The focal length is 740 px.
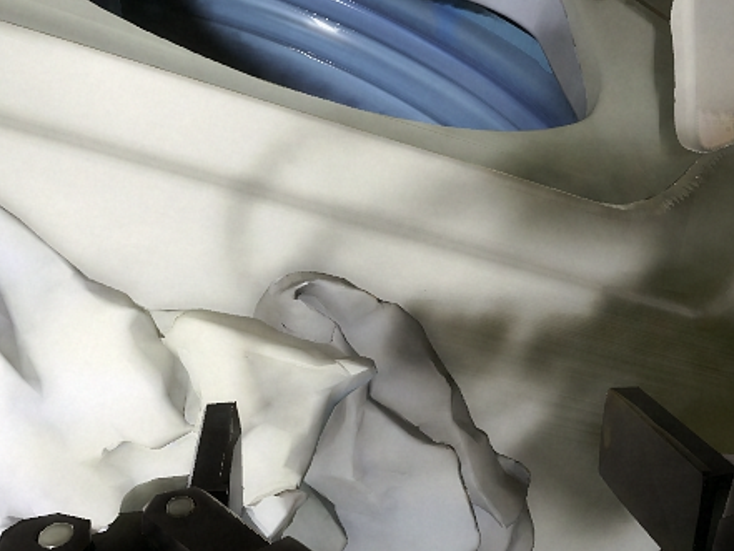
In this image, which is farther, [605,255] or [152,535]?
[605,255]

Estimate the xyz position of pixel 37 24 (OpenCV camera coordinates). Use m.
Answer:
(-0.163, -0.124, 0.354)

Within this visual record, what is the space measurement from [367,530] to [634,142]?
0.297 m

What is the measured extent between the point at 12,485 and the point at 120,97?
0.193 meters

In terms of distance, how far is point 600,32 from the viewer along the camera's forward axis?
2.030 feet

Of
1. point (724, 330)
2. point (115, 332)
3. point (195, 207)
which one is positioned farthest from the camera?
point (724, 330)

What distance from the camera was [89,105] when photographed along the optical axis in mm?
345

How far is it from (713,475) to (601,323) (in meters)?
0.297

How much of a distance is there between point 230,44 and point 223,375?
0.723 metres

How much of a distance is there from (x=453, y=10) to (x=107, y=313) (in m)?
0.678

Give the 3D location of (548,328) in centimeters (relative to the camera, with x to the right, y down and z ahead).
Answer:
(9.6, 2.9, 41.3)

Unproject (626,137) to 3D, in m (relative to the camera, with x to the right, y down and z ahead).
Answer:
(0.166, -0.089, 0.506)

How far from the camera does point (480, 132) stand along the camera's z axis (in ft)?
1.484

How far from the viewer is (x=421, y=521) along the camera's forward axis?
1.354 ft

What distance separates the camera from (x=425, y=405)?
1.343 feet

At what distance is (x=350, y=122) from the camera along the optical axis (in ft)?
1.320

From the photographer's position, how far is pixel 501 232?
41.2cm

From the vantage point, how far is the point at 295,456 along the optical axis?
36.6 cm

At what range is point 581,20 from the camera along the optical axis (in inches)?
25.32

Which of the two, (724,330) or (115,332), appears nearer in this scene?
(115,332)

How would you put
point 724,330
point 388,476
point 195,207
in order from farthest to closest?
1. point 724,330
2. point 388,476
3. point 195,207

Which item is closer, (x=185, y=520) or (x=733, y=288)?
(x=185, y=520)

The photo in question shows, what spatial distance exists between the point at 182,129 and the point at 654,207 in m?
0.267
